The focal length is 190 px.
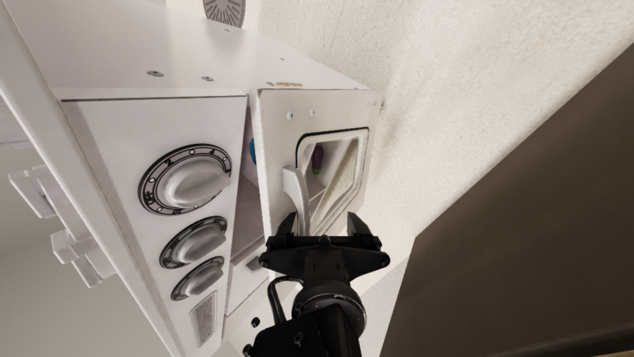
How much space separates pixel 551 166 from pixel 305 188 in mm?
304

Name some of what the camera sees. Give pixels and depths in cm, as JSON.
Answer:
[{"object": "stove knob", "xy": [187, 248], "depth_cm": 16.0}]

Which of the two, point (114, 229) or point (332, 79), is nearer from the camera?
point (114, 229)

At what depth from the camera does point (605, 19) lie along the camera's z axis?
258mm

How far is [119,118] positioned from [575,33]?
20.93 inches

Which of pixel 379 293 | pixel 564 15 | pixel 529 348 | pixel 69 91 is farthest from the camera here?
pixel 379 293

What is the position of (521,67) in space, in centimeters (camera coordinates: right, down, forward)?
(33.8, -18.3, 31.4)

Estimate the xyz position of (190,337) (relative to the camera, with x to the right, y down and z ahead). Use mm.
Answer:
(-213, 267, 318)

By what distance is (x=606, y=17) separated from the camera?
0.843 ft

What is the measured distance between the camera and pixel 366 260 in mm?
148

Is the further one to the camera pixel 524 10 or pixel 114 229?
pixel 524 10

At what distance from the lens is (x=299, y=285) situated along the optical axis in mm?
974

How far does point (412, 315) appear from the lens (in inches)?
11.11

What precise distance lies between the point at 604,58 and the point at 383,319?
0.841 metres

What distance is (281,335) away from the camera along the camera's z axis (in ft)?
0.286

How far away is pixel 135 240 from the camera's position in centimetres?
12.6

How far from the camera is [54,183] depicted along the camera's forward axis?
163mm

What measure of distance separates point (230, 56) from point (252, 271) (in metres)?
0.309
